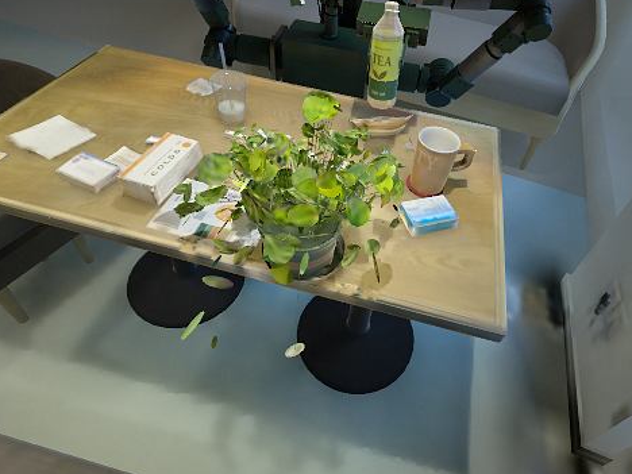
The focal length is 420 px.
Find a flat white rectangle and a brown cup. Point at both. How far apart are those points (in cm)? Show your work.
Flat white rectangle: pixel (70, 135), depth: about 94.2 cm
Brown cup: pixel (428, 172), depth: about 88.1 cm
Gap in the image plane: about 79.8 cm
Depth gap = 94.2 - 88.1 = 6.1 cm
Distance = sqrt(gap in the image plane^2 + depth gap^2) = sqrt(79.8^2 + 6.1^2) = 80.0 cm
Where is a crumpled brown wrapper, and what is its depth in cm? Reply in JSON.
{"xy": [384, 124], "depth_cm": 104.9}
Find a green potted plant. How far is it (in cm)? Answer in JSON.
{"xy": [293, 238], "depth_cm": 60.7}
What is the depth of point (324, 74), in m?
1.331
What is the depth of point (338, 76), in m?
1.327
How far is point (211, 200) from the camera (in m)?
0.574
